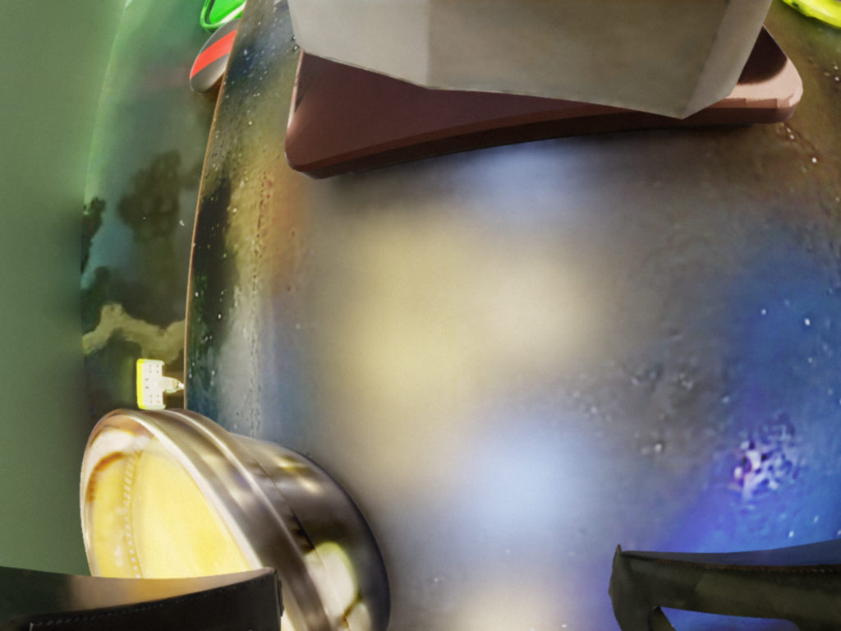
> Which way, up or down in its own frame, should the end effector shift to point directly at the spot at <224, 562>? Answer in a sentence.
It's down in the gripper's frame.
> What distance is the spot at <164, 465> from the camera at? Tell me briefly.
286mm.
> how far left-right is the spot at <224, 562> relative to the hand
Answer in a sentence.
That's 146mm left.
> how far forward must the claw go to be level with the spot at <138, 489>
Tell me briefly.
Approximately 238mm.
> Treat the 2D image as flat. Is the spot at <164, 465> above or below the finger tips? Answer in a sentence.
The spot at <164, 465> appears above the finger tips in the 2D image.
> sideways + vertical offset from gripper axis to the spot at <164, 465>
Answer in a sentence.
Go 216mm left and 40mm down.
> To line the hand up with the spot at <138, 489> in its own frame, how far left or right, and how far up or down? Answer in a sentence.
Move the gripper 270mm left and 77mm down.
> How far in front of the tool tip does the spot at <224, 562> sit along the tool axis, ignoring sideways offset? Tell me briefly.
172mm along the approach axis.
